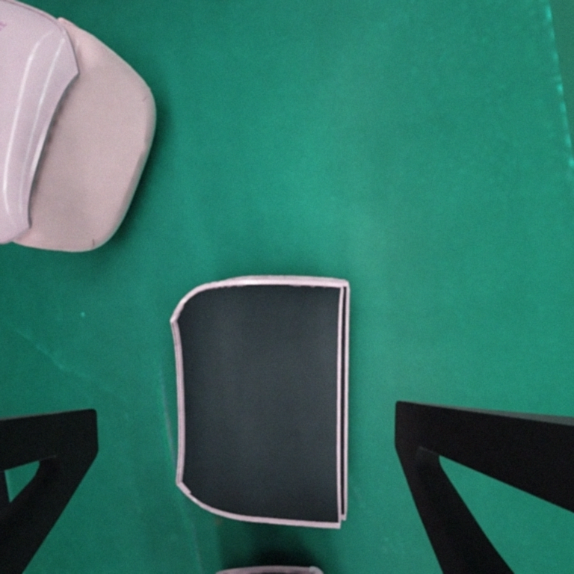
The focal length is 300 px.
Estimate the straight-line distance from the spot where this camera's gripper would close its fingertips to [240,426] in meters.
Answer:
0.056

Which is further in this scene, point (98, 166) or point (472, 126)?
point (98, 166)

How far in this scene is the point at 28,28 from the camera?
11.9 cm

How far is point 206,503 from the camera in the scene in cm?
13.1

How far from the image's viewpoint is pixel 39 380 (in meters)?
0.230

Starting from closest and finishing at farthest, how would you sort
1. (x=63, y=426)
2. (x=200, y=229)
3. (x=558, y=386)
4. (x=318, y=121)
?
1. (x=63, y=426)
2. (x=558, y=386)
3. (x=318, y=121)
4. (x=200, y=229)

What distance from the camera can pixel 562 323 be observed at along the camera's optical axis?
0.119 meters

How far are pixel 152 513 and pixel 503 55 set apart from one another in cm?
30.6

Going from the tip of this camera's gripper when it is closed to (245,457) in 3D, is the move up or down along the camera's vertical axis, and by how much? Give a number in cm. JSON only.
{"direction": "down", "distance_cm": 3.7}

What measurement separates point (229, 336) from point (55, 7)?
252 mm

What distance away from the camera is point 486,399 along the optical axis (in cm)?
12.9

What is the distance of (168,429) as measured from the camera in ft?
0.622

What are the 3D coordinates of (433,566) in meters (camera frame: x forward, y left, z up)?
(0.141, -0.068, -0.130)

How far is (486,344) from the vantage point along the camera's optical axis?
0.128 m

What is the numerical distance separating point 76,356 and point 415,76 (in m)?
0.261

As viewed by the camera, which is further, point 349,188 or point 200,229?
point 200,229

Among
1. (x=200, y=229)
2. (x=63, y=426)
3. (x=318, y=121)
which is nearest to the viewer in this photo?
(x=63, y=426)

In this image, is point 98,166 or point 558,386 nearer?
point 558,386

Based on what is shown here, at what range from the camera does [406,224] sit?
0.136 metres

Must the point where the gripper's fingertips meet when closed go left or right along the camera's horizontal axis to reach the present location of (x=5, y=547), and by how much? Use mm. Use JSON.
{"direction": "left", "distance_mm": 45}

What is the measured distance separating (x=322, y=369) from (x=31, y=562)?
1.029 ft

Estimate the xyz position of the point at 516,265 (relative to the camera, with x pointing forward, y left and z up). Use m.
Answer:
(0.123, -0.093, 0.009)

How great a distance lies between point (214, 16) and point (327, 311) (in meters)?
0.167

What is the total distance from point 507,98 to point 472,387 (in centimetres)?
11.9

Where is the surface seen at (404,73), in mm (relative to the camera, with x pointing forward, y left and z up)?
(132, -51, 93)

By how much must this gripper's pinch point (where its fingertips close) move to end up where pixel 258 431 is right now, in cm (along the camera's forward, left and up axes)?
(5.0, 0.1, -2.5)

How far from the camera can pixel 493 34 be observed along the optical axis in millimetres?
121
